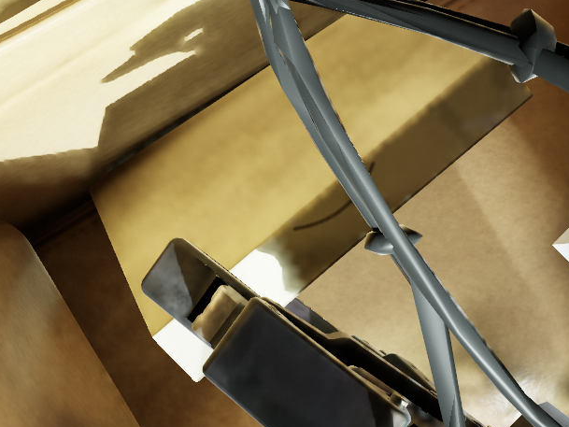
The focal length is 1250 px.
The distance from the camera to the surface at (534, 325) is fifty-nine centimetres.
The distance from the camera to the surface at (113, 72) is forty-six centimetres.
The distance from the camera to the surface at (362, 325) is sixty centimetres.
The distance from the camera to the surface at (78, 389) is fifty-two centimetres.
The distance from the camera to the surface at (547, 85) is sixty-one centimetres.
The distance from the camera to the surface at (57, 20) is thirty-six centimetres.
